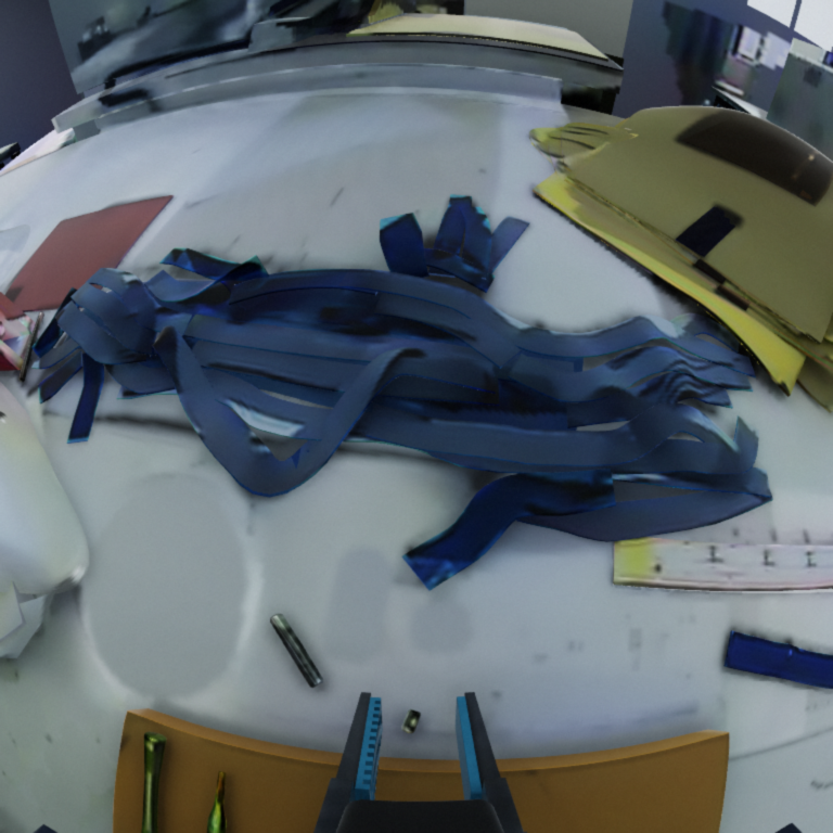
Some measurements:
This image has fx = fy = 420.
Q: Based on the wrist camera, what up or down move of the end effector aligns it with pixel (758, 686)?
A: down 3.7 cm
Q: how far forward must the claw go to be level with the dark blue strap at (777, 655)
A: about 1.6 cm
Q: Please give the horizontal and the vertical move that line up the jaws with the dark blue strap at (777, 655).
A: right 19.8 cm, down 2.3 cm
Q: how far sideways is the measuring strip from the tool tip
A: right 14.8 cm
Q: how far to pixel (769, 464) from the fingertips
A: about 26.0 cm
